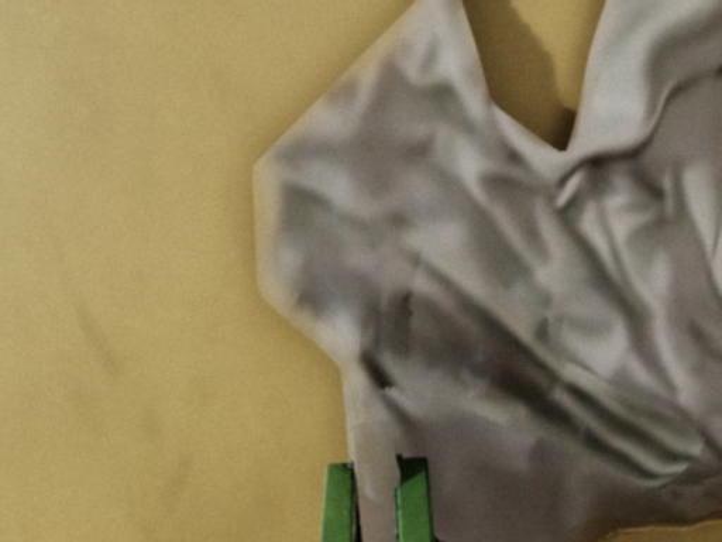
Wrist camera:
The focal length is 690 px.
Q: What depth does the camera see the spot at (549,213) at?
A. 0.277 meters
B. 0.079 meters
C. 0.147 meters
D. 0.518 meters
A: C.
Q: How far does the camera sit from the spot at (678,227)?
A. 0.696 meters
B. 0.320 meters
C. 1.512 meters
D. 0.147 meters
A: D.
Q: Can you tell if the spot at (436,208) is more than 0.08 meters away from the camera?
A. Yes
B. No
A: A.
